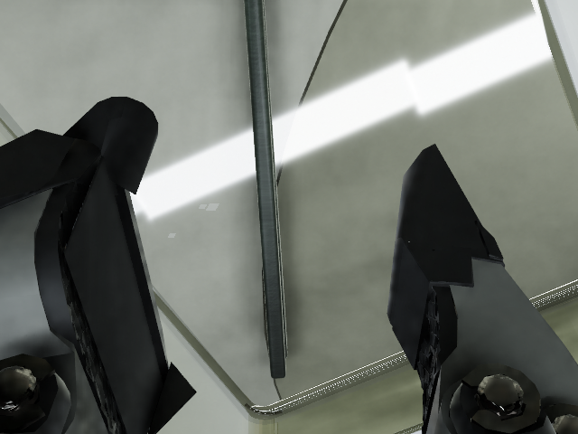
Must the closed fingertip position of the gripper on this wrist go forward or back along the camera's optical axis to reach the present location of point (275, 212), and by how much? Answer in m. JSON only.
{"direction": "forward", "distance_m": 0.090}

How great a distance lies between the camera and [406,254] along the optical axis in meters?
0.11

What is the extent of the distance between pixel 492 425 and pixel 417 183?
0.05 meters

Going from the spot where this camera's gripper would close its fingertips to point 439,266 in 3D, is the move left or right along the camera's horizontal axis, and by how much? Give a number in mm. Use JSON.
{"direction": "right", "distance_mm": 23}

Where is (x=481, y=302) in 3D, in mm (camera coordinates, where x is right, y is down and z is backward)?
(26, 12, -102)

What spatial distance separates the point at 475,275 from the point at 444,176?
20 millimetres

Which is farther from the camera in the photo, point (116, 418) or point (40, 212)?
point (116, 418)

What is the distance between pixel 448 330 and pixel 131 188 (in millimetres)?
47

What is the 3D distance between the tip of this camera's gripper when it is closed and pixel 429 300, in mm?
37

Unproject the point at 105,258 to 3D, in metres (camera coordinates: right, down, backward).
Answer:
(-0.024, 0.005, -0.098)

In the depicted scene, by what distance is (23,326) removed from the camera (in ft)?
0.27

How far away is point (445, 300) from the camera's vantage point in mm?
103

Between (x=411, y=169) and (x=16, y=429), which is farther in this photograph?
(x=411, y=169)

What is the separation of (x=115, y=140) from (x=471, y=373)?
5.2 cm

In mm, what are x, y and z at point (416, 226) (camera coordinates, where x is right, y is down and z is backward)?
(19, 1, -112)

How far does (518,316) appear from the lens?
0.10 meters

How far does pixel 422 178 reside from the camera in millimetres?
119

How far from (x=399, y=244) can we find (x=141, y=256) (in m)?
0.04

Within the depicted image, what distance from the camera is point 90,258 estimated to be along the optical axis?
0.305ft

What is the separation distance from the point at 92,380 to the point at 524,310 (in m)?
0.06

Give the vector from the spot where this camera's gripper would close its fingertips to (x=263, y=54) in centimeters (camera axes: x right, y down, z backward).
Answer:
(-0.5, -3.8, -6.4)

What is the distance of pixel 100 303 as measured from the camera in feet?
0.32

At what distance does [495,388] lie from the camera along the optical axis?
0.270 feet

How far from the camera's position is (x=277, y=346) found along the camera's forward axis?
0.25m

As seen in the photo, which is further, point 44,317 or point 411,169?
point 411,169
